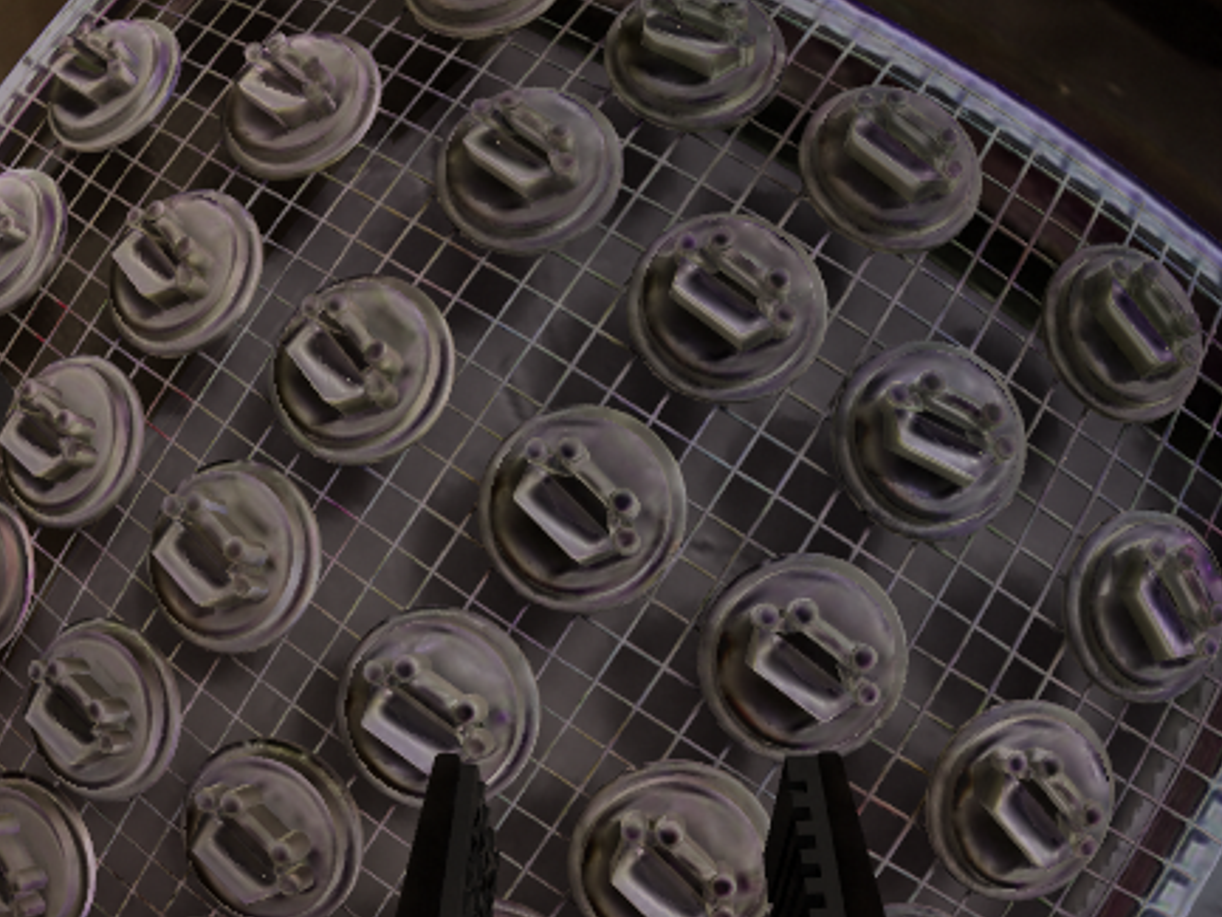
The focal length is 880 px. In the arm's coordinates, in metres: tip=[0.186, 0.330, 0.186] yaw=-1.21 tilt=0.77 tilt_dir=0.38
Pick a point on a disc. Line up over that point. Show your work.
Disc: pixel (800, 647)
Going straight down, the gripper lands at: (637, 701)
Offset right in the image ≈ 0.050 m
Offset up in the image ≈ 0.020 m
Image right, in the arm's axes = (cos(yaw), sin(yaw)) = (cos(-1.21), sin(-1.21)) = (0.353, -0.936)
Image up, in the arm's axes = (-sin(yaw), cos(yaw)) = (0.936, 0.353)
Move = offset right × image right + offset up × image up = 0.050 × (0.353, -0.936) + 0.020 × (0.936, 0.353) = (0.036, -0.040) m
New position = tip + move = (0.186, 0.330) + (0.036, -0.040) = (0.222, 0.290) m
Length of the move = √(0.036² + (-0.040)²) = 0.054 m
Lined up to begin with (within 0.02 m)? 0.054 ≥ 0.02, so no
